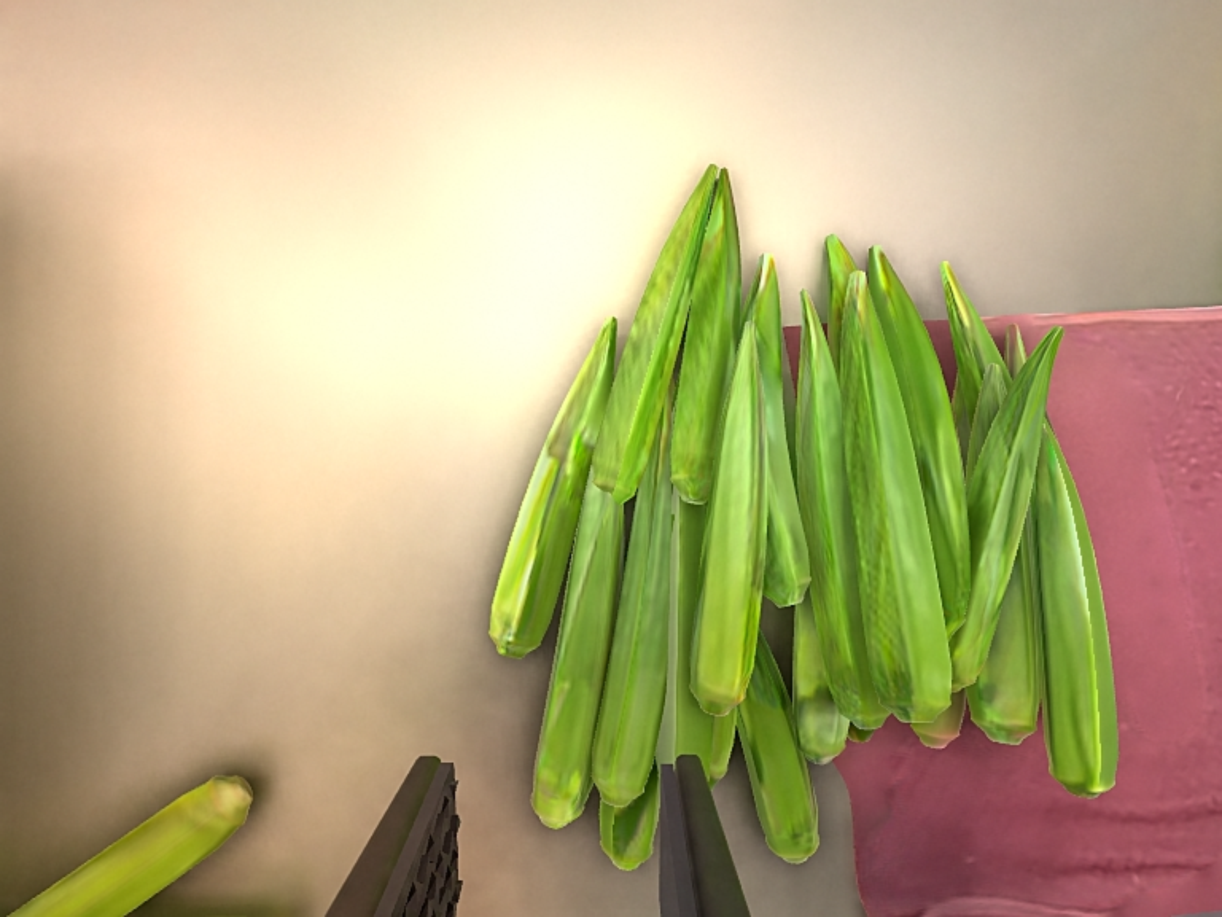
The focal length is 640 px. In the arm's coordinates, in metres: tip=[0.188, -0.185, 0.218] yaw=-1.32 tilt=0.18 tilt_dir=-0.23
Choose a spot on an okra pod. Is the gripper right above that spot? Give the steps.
Okra pod: pixel (118, 870)
Spot straight below the gripper: (557, 610)
Error right in the picture ≈ -0.155 m
Error up in the picture ≈ -0.082 m
Picture right, in the arm's axes = (cos(yaw), sin(yaw)) = (cos(-1.32), sin(-1.32)) = (0.248, -0.969)
Picture up, in the arm's axes = (-sin(yaw), cos(yaw)) = (0.969, 0.248)
Move = error right × picture right + error up × picture up = -0.155 × (0.248, -0.969) + (-0.082) × (0.969, 0.248) = (-0.118, 0.130) m
New position = tip + move = (0.188, -0.185) + (-0.118, 0.130) = (0.070, -0.055) m
Distance to move = √((-0.118)² + 0.130²) = 0.176 m
Lined up (within 0.02 m)? 0.176 ≥ 0.02, so no
